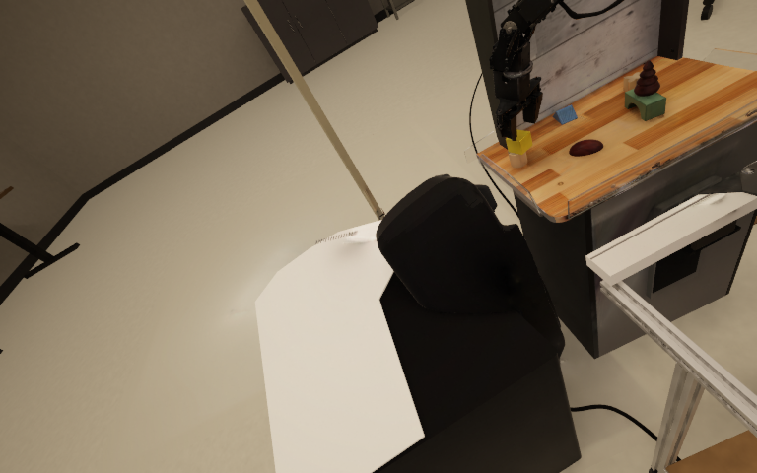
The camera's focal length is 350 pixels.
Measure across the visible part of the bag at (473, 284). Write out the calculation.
Actual span ~ 17.2 cm
Edges: (438, 312), (527, 243)
Apparent span = sqrt((527 - 438)**2 + (312 - 243)**2) = 113 px
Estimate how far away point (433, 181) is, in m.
0.502
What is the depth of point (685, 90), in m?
0.576
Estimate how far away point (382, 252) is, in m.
0.562
